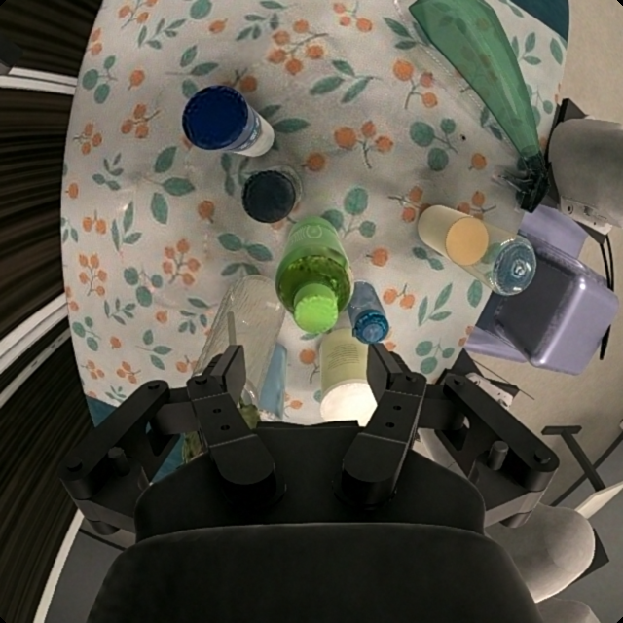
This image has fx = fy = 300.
**Depth order question: does the blue-capped white bottle at pixel (266, 134) come after the green bottle at pixel (310, 264) going away from the camera?**
yes

**Depth check: is the spot at (348, 197) in front of the clear beige container at pixel (481, 249) from the camera's point of view?**
no

**Depth to the spot at (328, 87), please. Roughly is fine.**
About 11in from the camera.

**What depth does the camera see the spot at (310, 91) at? Roughly is fine.**
12in or so.

**Let me check the distance from the translucent green container at pixel (478, 35) to the blue-capped white bottle at pixel (266, 134). Roughly is fine.**
Roughly 10in in a straight line.

